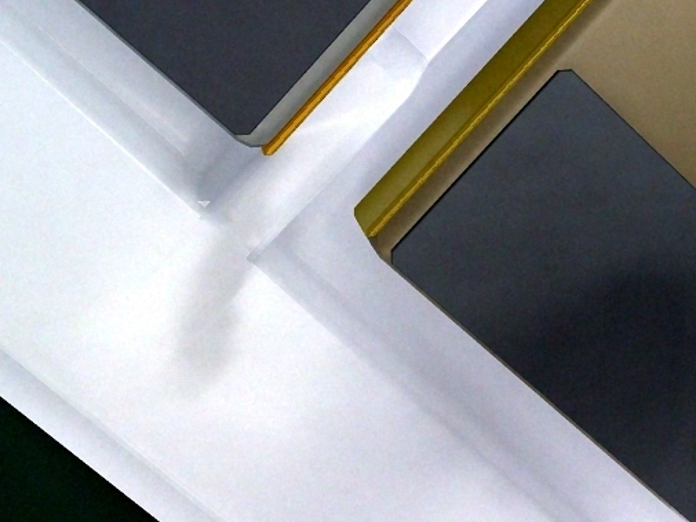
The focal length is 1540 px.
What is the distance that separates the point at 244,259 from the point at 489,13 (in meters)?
0.036

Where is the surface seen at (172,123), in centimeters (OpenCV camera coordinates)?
(-1.8, -1.4, 15.7)

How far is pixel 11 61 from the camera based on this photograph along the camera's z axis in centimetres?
14.5

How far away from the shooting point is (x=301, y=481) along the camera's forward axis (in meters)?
0.162

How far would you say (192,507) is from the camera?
0.172m

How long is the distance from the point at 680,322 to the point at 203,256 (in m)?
0.050

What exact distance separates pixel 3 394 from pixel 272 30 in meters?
0.051

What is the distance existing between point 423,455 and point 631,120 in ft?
0.135

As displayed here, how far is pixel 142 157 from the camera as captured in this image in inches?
5.92

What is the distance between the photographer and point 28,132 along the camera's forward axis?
14.7 centimetres

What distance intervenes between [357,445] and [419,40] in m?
0.043

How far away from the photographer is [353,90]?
0.151 m

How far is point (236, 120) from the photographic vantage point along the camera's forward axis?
0.147 m

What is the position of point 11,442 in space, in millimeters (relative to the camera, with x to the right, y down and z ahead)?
(-37, 20, 169)

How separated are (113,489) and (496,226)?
0.177 feet

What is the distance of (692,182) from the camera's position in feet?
0.511

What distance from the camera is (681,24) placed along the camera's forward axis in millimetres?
151

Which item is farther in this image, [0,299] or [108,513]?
[108,513]

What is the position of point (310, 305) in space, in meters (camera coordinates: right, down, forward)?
(-0.004, 0.005, 0.157)
